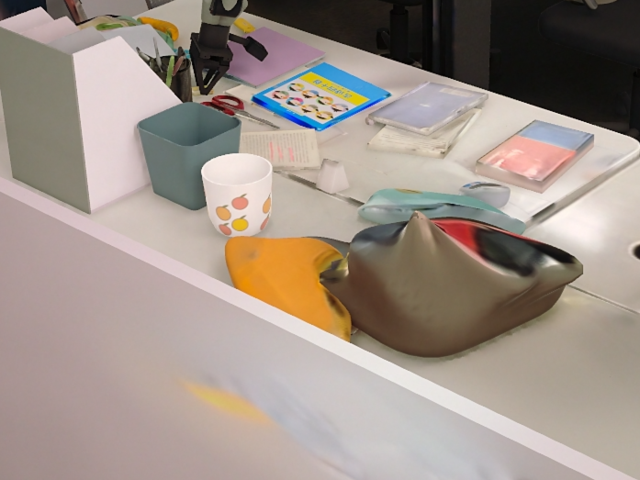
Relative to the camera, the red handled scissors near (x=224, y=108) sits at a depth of 2.99 m.
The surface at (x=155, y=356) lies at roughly 2.23 m from the camera.
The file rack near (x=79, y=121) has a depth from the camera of 2.57 m.
